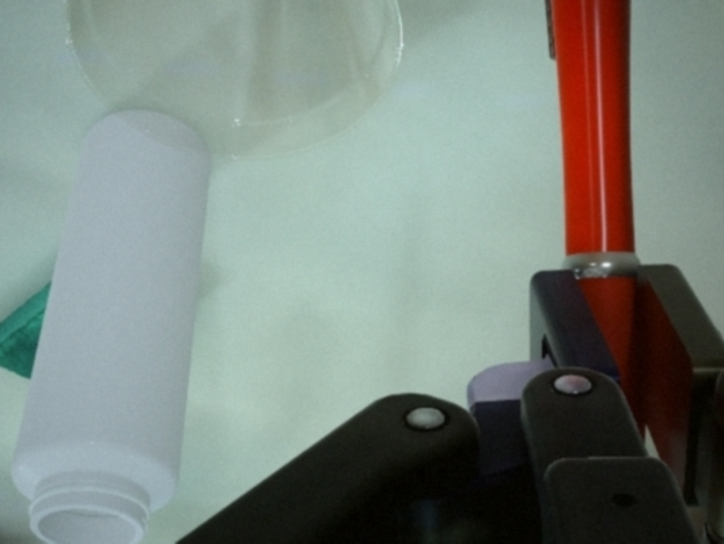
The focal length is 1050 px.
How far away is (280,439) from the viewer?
24.50 inches

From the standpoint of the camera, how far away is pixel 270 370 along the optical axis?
1.847 feet

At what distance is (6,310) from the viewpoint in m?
0.518

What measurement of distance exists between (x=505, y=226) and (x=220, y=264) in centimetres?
13.4

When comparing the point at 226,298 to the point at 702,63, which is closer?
the point at 702,63

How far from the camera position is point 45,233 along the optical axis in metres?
0.472

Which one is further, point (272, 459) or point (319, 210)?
point (272, 459)

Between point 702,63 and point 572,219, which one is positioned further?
point 702,63

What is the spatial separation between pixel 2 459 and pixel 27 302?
172 millimetres

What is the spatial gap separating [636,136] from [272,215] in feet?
0.521

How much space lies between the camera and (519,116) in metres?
0.420

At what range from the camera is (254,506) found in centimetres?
10.5

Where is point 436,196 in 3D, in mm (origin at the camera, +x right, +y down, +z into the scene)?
(33, -33, 456)

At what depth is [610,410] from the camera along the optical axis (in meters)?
0.118

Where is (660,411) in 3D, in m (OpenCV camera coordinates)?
(0.043, 0.020, 0.151)

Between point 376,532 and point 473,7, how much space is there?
0.282 metres

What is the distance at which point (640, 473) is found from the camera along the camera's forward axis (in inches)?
3.90
